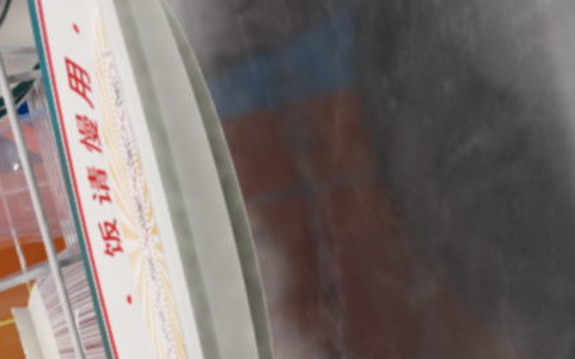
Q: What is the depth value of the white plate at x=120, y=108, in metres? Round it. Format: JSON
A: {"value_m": 0.14}
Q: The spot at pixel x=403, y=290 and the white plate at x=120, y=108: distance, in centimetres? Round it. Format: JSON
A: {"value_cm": 8}
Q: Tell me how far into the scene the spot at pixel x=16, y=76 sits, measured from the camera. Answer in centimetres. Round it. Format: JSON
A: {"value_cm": 28}
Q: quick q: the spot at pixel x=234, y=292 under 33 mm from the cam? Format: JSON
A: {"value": false}
